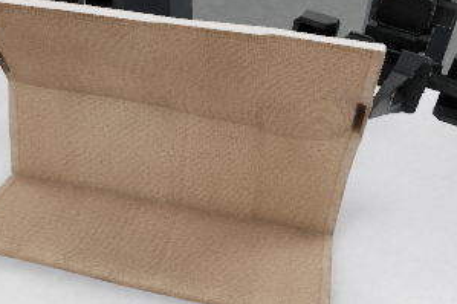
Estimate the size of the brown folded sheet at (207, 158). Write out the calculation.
Physical size ~ 33.2 cm
Edges: (9, 119), (345, 186)
Size in the image = sqrt((345 - 9)**2 + (186 - 119)**2) = 343 px
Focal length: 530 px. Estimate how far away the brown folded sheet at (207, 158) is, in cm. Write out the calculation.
Distance from the camera = focal length * physical size / size in the image = 530 * 33.2 / 343 = 51.3 cm
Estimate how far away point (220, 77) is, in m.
0.434
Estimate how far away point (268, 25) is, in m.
2.365
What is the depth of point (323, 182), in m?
0.479
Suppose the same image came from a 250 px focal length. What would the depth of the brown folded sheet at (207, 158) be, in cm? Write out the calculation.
Distance from the camera = focal length * physical size / size in the image = 250 * 33.2 / 343 = 24.2 cm
